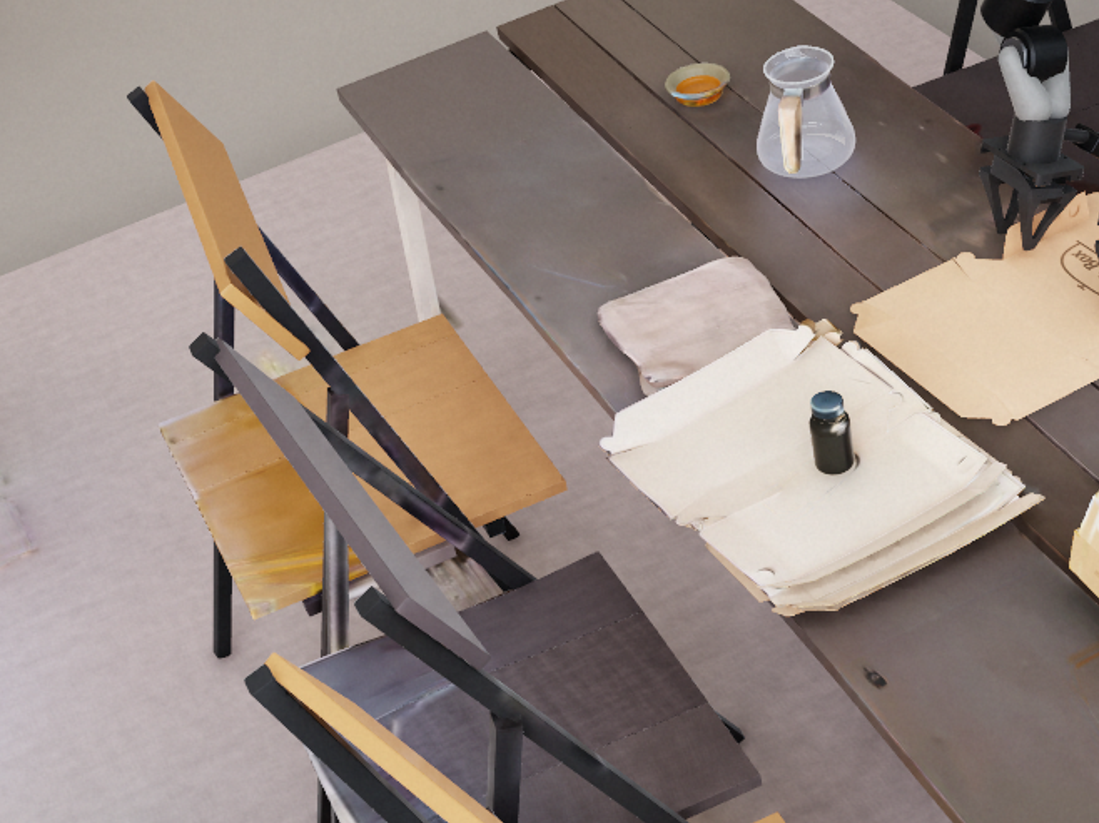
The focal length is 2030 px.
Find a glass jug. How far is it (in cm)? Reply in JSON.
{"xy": [809, 121], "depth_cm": 236.3}
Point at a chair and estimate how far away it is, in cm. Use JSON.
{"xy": [461, 469], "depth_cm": 250.4}
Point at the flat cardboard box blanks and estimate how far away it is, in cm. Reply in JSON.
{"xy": [799, 531], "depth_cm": 193.2}
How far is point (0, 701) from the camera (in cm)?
294.8
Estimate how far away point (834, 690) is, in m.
2.74
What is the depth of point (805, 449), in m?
2.02
